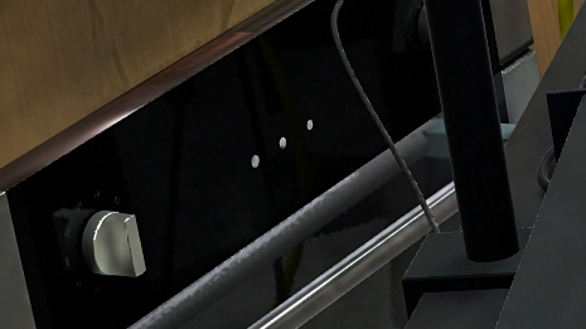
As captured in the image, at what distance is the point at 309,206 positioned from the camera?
2369 millimetres

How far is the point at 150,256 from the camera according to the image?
2240 millimetres

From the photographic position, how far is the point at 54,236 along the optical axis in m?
2.166

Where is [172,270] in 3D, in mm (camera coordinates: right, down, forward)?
(-73, 64, 2257)

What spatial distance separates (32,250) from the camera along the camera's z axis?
7.054 ft

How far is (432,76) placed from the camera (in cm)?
247.3

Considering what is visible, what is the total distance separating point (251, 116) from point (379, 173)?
148mm

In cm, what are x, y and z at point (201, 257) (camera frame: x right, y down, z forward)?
(-5.6, 5.7, 228.0)

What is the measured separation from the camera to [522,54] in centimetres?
256.6

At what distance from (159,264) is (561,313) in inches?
26.38

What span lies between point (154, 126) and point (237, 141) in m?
0.084

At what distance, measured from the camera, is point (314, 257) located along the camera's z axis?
2377mm

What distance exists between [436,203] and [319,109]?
0.103 meters

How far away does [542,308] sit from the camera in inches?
63.59
